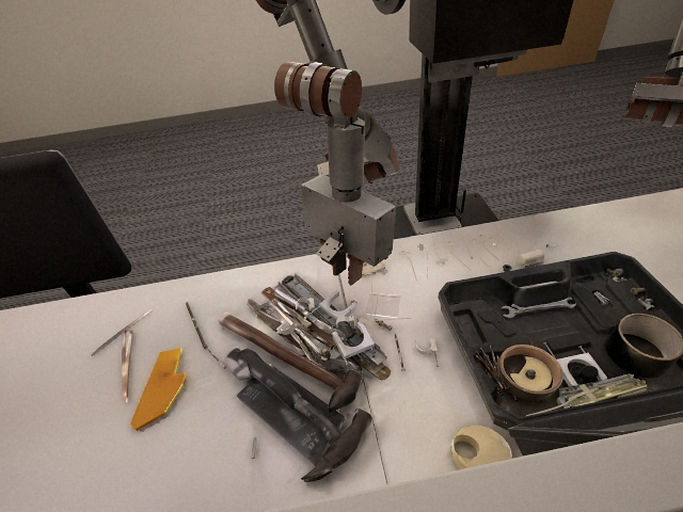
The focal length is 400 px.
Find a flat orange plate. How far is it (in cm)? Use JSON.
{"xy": [160, 385], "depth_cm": 67.1}
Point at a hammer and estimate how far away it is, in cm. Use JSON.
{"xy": [252, 362], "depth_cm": 65.1}
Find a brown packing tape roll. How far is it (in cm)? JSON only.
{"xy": [668, 334], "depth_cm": 61.3}
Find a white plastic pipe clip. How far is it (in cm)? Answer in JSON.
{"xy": [587, 358], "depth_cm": 62.6}
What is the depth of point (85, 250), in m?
1.076
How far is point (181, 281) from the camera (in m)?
0.866
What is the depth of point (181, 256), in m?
2.100
